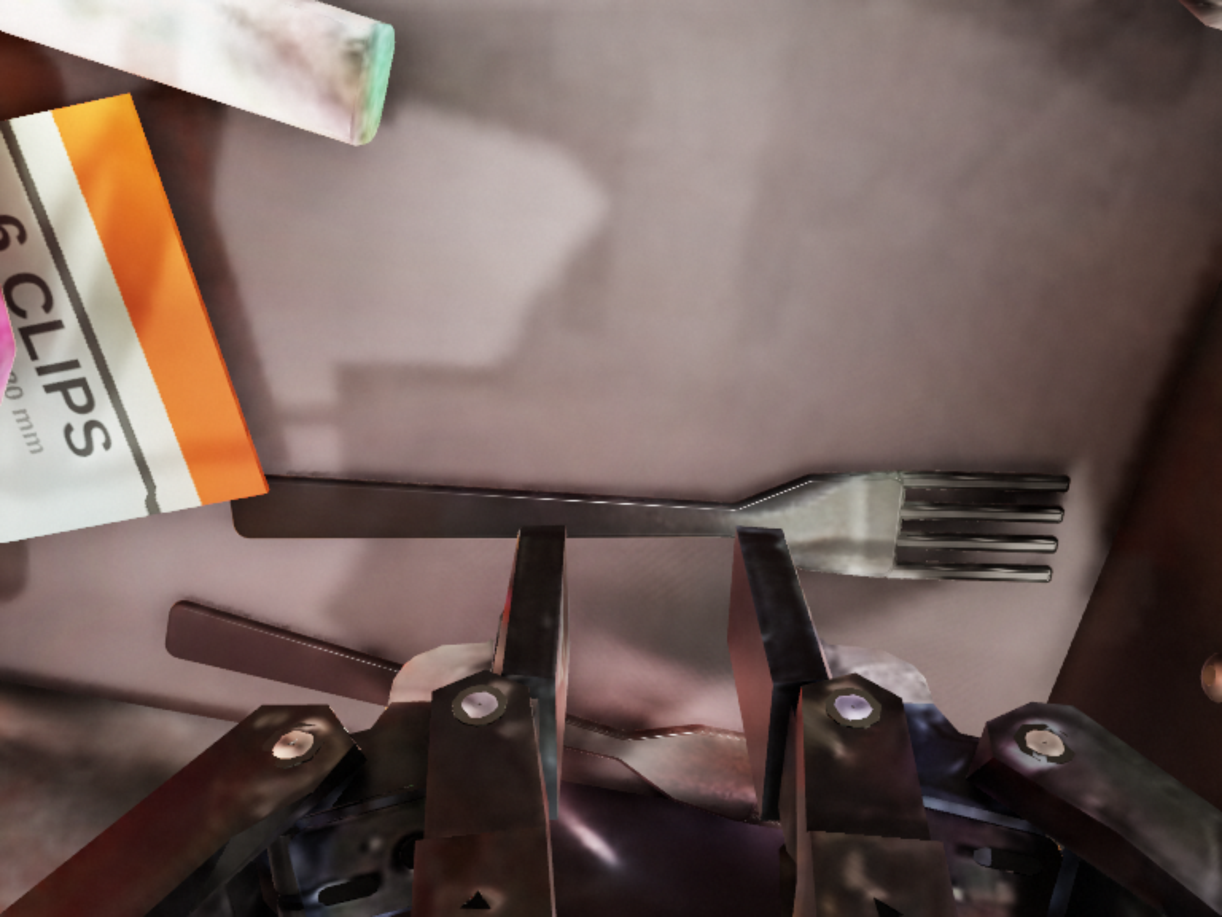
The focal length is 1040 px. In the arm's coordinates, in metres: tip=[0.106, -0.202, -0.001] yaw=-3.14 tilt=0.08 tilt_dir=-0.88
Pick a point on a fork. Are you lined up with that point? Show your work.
Fork: at (823, 538)
Spot straight below the gripper: (652, 460)
Error right in the image ≈ 0.033 m
Error up in the image ≈ -0.014 m
Image right, in the arm's axes = (cos(yaw), sin(yaw)) = (cos(-3.14), sin(-3.14)) = (-1.000, -0.002)
Image up, in the arm's axes = (-sin(yaw), cos(yaw)) = (0.002, -1.000)
Move = error right * image right + error up * image up = 0.033 * (-1.000, -0.002) + (-0.014) * (0.002, -1.000) = (-0.033, 0.014) m
New position = tip + move = (0.106, -0.202) + (-0.033, 0.014) = (0.073, -0.188) m
Distance to move = sqrt((-0.033)^2 + 0.014^2) = 0.036 m
Lined up (within 0.02 m)? 0.036 >= 0.02, so no
